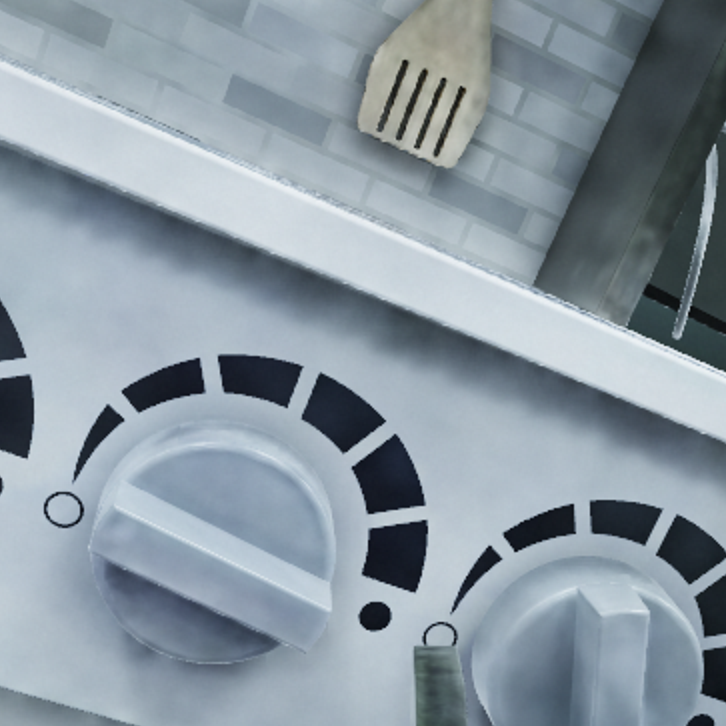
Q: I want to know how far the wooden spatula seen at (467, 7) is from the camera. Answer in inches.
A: Looking through the camera, the wooden spatula seen at (467, 7) is about 16 in away.
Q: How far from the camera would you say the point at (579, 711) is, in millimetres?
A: The z-distance from the camera to the point at (579, 711) is 169 mm.
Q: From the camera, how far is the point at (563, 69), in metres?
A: The point at (563, 69) lies at roughly 0.43 m from the camera.
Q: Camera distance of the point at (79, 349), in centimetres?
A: Looking through the camera, the point at (79, 349) is about 17 cm away.
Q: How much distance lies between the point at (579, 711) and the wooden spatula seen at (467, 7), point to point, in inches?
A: The point at (579, 711) and the wooden spatula seen at (467, 7) are 12 in apart.
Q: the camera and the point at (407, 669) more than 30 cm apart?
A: no
